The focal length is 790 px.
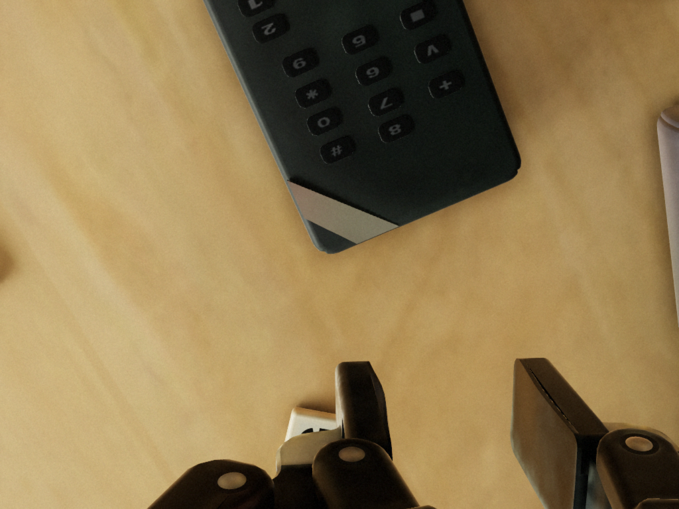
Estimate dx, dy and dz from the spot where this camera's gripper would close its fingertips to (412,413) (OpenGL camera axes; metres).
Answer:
(0.000, -0.017, -0.069)

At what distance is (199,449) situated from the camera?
0.781ft

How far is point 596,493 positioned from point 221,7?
0.126 metres

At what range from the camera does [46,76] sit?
20.5cm

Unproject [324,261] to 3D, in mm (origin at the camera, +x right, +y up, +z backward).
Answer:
(-4, -2, -224)

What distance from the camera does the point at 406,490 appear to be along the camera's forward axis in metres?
0.111

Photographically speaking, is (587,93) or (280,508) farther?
(587,93)

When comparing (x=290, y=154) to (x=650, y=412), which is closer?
(x=290, y=154)

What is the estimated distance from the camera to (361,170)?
18.8 centimetres

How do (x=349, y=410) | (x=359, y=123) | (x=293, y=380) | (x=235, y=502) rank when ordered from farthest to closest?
(x=293, y=380) → (x=359, y=123) → (x=349, y=410) → (x=235, y=502)

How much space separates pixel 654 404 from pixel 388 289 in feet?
0.301

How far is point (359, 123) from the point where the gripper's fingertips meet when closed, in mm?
66

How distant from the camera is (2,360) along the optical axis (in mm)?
226

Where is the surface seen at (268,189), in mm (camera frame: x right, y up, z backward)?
(-20, 18, -217)

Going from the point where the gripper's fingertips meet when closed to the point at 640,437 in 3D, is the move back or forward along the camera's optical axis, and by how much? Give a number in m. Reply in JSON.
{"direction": "back", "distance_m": 0.044}

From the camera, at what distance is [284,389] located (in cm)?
23.4

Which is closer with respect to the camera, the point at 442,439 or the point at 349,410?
the point at 349,410

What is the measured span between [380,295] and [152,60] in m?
0.090

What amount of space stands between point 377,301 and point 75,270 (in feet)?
0.280

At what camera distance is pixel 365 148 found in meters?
0.187

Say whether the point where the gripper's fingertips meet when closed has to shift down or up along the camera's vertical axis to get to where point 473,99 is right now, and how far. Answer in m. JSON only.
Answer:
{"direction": "up", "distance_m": 0.068}

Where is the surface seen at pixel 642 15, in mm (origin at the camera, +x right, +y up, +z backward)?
(81, 64, -210)

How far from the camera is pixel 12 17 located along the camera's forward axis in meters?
0.201

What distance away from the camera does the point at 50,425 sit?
233mm

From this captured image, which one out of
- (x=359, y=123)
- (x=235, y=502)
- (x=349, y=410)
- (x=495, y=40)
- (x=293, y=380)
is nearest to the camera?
(x=235, y=502)

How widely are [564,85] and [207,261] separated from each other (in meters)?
0.109

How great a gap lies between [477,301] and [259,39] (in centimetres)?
10.0
